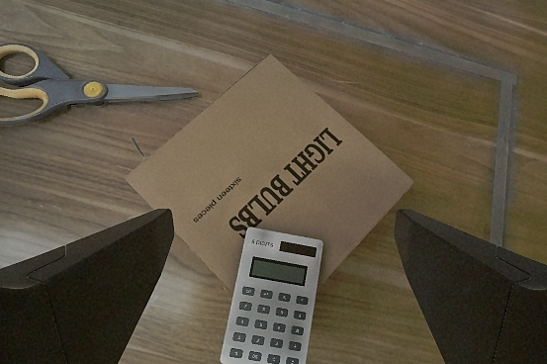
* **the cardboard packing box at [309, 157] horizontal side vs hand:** right
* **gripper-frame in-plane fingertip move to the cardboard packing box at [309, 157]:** 0.016 meters to the right / 0.022 meters down
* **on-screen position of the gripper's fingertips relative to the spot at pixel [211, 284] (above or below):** above
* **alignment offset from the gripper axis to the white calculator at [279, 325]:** 0.005 meters to the left / 0.114 meters down
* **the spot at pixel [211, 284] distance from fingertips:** 0.225 meters
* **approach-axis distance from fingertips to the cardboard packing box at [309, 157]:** 0.145 meters
